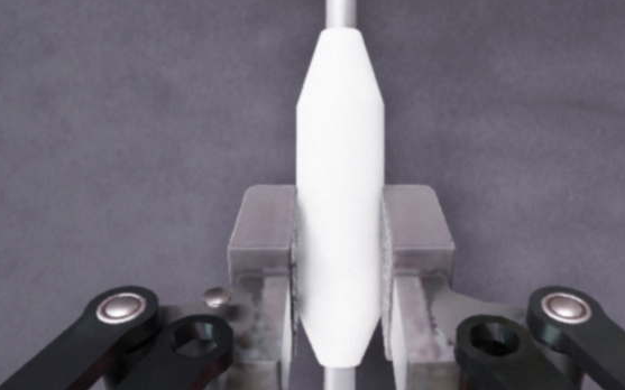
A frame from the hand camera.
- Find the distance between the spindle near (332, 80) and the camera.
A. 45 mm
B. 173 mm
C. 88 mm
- C
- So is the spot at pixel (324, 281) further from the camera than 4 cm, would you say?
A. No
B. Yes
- B
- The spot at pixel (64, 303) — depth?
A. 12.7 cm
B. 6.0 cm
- A
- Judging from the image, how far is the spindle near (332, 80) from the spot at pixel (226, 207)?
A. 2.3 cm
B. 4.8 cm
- B
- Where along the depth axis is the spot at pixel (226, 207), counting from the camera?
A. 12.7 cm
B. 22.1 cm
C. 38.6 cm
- A
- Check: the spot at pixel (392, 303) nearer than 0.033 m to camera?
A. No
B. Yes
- A
